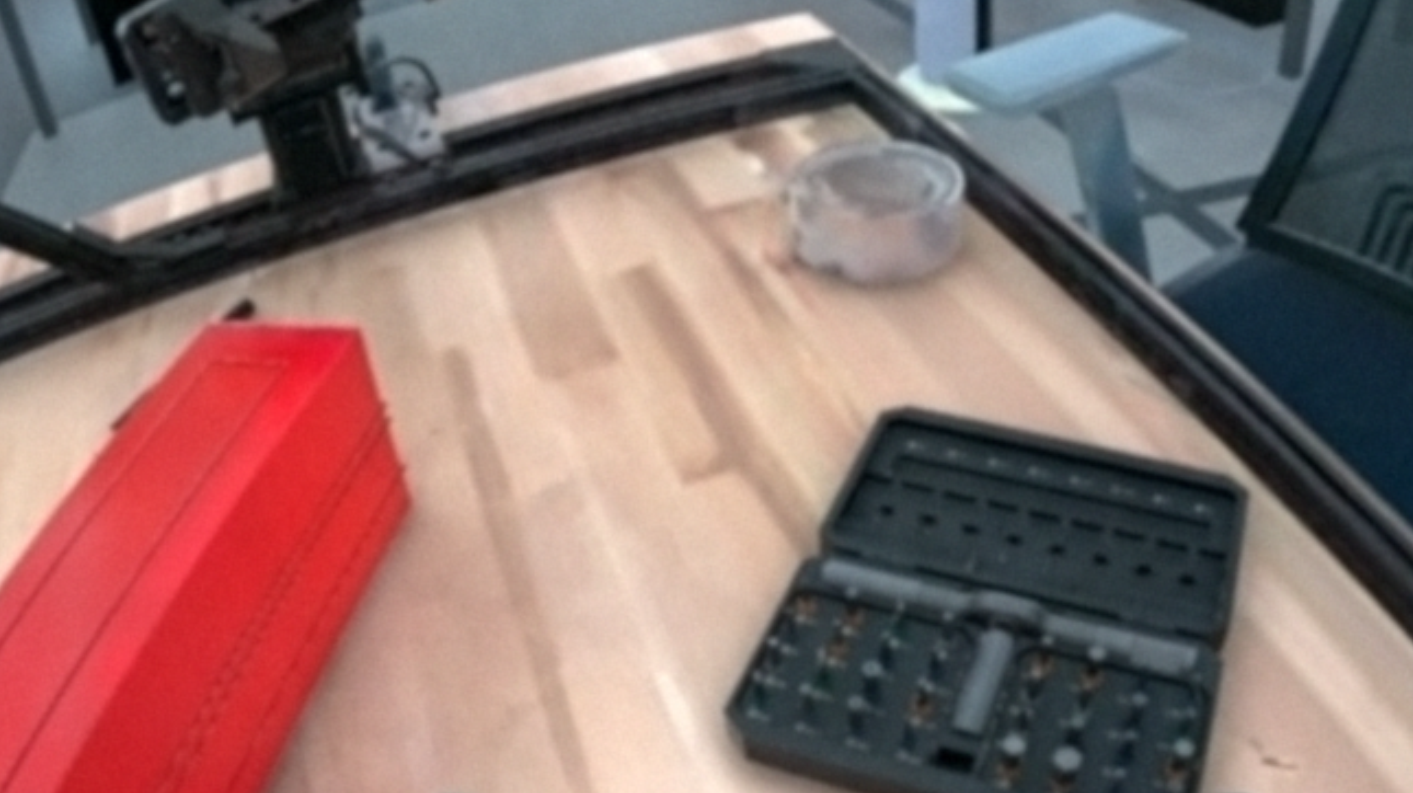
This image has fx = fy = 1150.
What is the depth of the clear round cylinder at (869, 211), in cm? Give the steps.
Real size ≈ 9.2 cm
Edge pixels: (790, 211), (961, 211)
Size in the image = 961 − 790 = 171 px
Depth = focal length × real size ÷ size in the image = 1150 × 9.2 ÷ 171 = 61.9 cm
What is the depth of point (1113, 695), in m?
0.385
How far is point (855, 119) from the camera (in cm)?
75.1
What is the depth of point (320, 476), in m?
0.409
